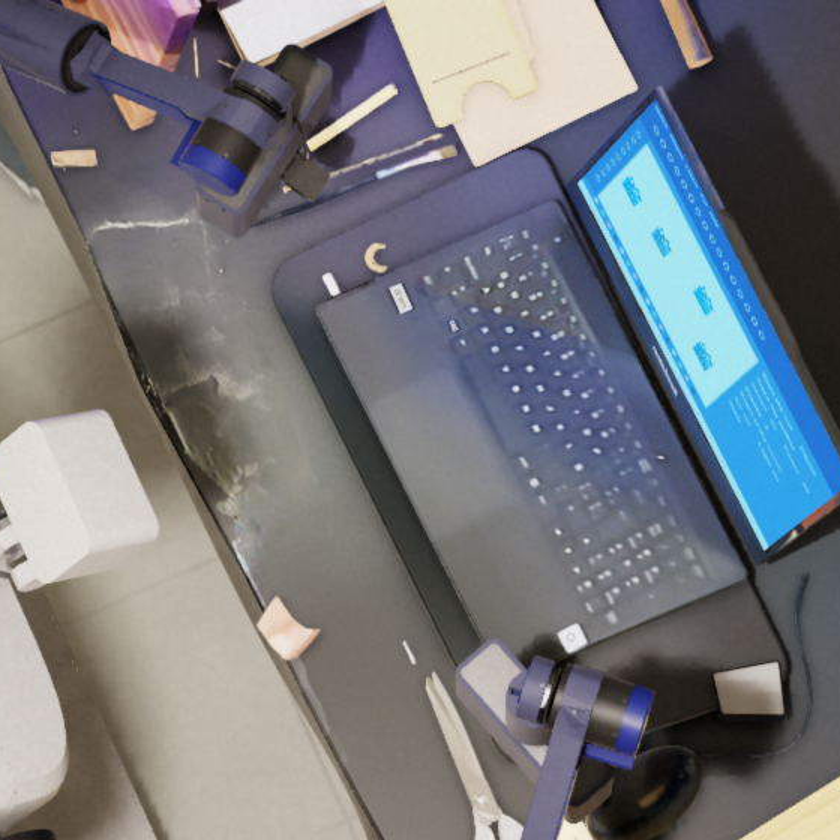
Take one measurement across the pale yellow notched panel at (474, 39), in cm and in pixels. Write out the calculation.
Real size ≈ 9.7 cm
Edges: (411, 66), (512, 24)
Apparent size = √((512 − 411)² + (66 − 24)²) = 109 px
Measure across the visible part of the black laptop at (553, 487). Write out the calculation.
Real size ≈ 37.3 cm
Edges: (435, 250), (626, 632)
Apparent size = √((626 − 435)² + (632 − 250)²) = 427 px
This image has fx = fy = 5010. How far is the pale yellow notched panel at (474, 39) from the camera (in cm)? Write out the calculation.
Depth = focal length × real size / apparent size = 5010 × 9.7 / 109 = 445.8 cm
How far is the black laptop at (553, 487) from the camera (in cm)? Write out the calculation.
Depth = focal length × real size / apparent size = 5010 × 37.3 / 427 = 437.6 cm
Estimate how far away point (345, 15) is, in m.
4.387
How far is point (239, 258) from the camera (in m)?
4.355
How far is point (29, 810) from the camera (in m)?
3.729
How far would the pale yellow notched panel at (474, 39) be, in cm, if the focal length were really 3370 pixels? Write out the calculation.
Depth = focal length × real size / apparent size = 3370 × 9.7 / 109 = 299.9 cm
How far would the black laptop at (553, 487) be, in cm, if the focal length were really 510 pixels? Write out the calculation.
Depth = focal length × real size / apparent size = 510 × 37.3 / 427 = 44.6 cm
